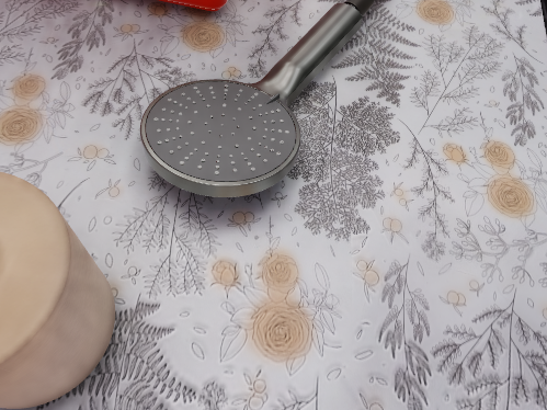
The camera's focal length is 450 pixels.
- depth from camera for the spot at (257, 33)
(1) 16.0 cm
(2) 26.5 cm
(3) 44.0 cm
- 3
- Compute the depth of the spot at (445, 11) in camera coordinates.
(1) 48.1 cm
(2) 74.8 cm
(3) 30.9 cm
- 1
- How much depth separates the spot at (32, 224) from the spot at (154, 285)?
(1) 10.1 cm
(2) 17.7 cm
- 1
